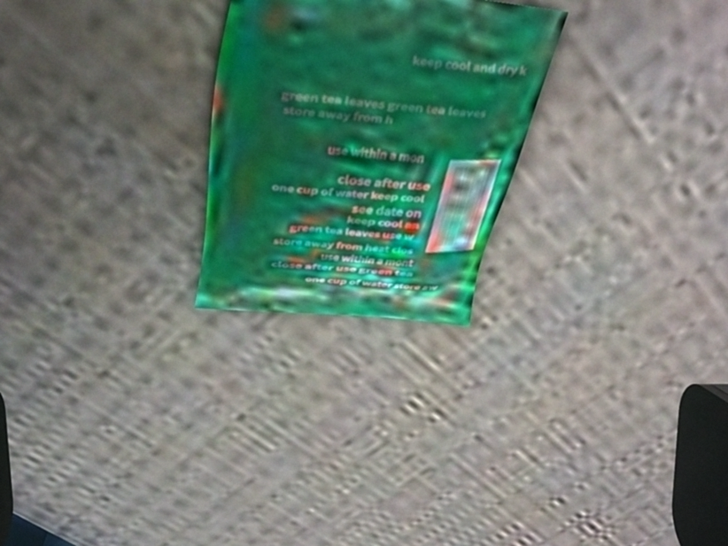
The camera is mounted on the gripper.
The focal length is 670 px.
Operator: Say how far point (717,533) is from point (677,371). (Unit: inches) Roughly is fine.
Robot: 7 in
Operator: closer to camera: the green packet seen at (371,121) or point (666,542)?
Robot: The green packet seen at (371,121)
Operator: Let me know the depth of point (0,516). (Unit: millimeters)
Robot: 83 mm
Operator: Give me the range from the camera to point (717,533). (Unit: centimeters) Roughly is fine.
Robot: 8 cm
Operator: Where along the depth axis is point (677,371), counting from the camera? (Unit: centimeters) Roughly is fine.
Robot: 23 cm
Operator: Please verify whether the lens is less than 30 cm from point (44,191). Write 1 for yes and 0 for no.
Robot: 1
